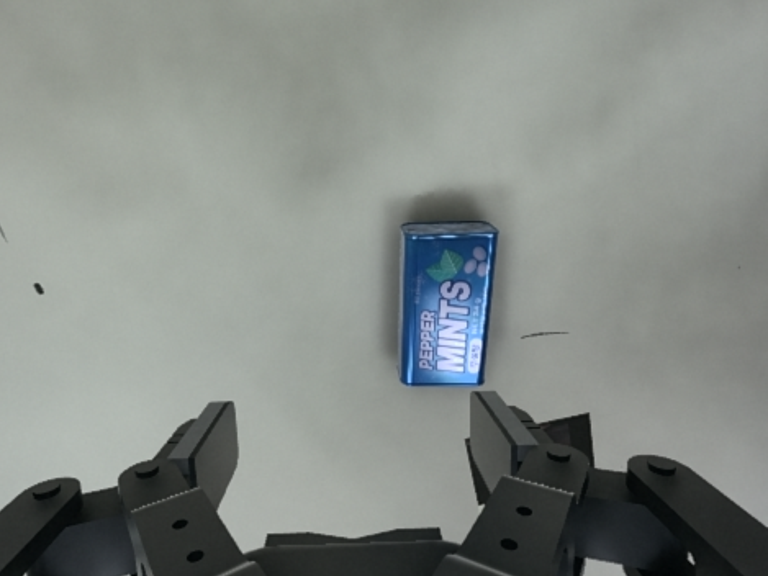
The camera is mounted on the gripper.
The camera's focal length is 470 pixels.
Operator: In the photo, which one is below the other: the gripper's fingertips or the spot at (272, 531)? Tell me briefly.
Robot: In the photo, the spot at (272, 531) is below the gripper's fingertips.
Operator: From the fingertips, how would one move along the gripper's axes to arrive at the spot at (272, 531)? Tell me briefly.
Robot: To get to the spot at (272, 531): 49 mm left, 130 mm down and 124 mm forward.
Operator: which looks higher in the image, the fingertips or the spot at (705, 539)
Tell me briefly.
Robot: The fingertips are higher in the image.
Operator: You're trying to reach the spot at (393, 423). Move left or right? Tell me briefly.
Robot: Right, I think.
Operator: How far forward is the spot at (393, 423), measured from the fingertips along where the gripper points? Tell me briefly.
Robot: Approx. 108 mm.
